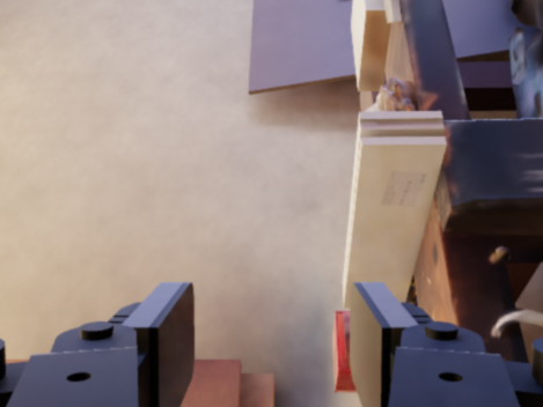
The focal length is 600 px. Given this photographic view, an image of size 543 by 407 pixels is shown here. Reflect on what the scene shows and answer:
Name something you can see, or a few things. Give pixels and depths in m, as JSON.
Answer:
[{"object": "cream board", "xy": [384, 232], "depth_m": 0.954}]

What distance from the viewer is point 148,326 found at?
10.2 cm

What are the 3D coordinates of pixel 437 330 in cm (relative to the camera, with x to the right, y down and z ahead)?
(2.5, 1.9, 9.1)

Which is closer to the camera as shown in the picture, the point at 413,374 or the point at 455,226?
the point at 413,374

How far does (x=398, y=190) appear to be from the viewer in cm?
87.2

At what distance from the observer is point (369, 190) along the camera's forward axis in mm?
873

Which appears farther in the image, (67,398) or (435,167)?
(435,167)

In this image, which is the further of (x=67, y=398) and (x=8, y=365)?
(x=8, y=365)

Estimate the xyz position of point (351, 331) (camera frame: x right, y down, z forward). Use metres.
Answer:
(0.018, 0.029, 0.137)

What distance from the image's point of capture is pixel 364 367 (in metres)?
0.119

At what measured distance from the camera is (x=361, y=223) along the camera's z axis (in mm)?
936

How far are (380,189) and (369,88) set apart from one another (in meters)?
0.570

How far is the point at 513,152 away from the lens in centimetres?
82.4

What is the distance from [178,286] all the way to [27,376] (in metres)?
0.066

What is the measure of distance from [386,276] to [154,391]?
38.62 inches

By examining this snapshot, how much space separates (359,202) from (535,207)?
9.53 inches

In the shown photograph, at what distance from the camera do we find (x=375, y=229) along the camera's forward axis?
0.947 metres

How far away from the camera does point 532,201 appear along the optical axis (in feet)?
2.557
